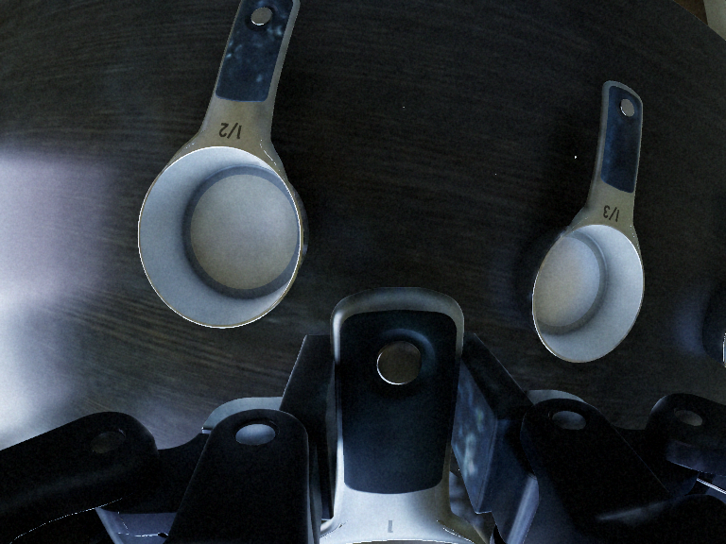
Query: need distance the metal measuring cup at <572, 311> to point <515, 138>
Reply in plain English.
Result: A straight line from the metal measuring cup at <572, 311> to point <515, 138> would be 0.093 meters long.
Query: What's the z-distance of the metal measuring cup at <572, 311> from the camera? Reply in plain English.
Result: As far as I can tell, the metal measuring cup at <572, 311> is 0.168 meters from the camera.
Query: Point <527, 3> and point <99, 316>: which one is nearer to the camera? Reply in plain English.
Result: For point <527, 3> versus point <99, 316>, closer to the camera is point <527, 3>.
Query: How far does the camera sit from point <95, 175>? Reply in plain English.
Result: The range from the camera to point <95, 175> is 0.161 meters.
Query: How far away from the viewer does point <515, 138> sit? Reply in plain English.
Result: The camera is separated from point <515, 138> by 0.156 meters.
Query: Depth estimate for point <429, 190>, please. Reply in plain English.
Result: From where the picture was taken, point <429, 190> is about 0.161 meters away.
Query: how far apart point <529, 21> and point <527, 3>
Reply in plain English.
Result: The actual distance between point <529, 21> and point <527, 3> is close to 0.012 meters.
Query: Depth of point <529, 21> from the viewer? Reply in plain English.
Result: Point <529, 21> appears at a camera distance of 0.145 meters.
